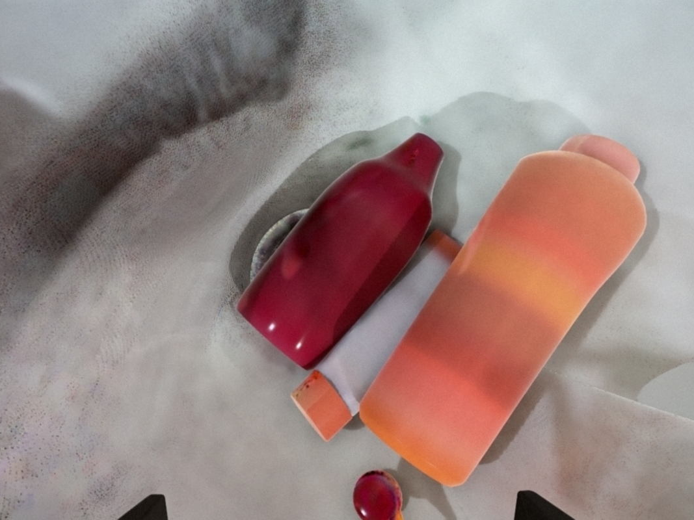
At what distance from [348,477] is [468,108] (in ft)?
0.906

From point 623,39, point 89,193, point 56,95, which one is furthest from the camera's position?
point 623,39

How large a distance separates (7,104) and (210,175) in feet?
0.418

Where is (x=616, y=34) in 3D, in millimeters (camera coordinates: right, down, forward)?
(152, -127, 265)

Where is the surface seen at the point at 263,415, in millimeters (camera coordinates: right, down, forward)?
(-60, 111, 324)

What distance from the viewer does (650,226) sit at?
0.301 m

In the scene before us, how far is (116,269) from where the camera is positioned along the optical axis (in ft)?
0.875

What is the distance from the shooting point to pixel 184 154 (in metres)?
0.257

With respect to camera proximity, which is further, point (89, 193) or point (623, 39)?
point (623, 39)

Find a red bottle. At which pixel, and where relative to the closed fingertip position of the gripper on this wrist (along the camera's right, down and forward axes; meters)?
(345, 244), offset (0.000, -0.065, 0.199)

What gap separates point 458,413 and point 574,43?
9.06 inches

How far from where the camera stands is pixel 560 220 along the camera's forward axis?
0.245 metres

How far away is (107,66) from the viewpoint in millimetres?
184

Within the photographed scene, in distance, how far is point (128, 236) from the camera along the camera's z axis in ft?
0.867

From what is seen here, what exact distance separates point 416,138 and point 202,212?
0.526 ft

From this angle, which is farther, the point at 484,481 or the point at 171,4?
the point at 484,481

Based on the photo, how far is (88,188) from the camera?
21.3 cm

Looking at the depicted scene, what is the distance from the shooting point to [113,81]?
0.609 ft

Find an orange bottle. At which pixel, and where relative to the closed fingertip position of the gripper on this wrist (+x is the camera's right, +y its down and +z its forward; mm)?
(592, 194), offset (129, -88, 147)
